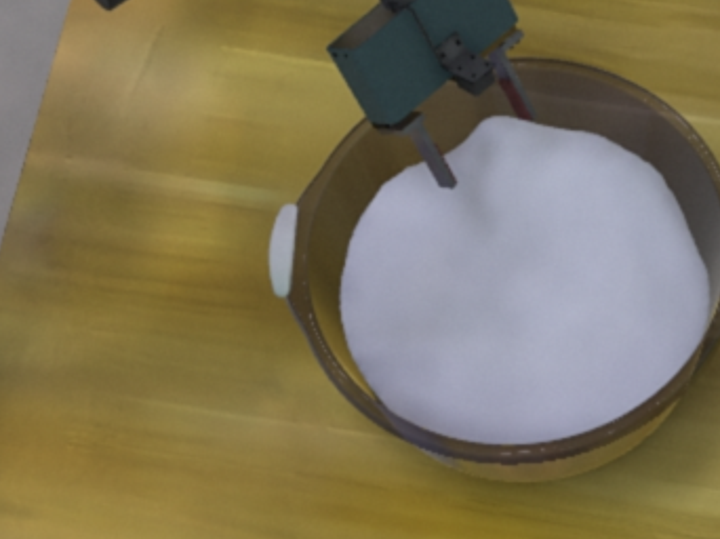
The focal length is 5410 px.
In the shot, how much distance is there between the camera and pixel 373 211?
14.985 ft

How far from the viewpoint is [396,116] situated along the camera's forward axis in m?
4.37

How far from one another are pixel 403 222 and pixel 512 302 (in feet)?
0.39

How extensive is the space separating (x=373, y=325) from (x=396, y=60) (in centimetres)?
26.8

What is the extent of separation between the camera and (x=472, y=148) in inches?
178.99

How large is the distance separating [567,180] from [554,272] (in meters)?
0.08

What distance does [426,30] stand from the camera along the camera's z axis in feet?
14.36

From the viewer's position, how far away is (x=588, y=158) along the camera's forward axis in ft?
14.91

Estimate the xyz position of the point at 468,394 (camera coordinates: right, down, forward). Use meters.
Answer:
(0.090, 0.104, 4.481)

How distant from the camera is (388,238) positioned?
4.55m

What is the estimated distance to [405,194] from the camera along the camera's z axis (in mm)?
4563

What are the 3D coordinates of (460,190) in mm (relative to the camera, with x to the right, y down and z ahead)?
(84, -66, 4540)

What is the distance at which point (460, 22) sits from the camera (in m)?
4.40

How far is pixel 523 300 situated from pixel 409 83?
0.24 m

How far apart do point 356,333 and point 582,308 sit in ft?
0.62

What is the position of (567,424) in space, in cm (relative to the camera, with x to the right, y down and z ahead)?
(17.1, 12.7, 446.1)

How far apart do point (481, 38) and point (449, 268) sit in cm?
22.4

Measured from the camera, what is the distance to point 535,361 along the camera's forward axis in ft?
14.70
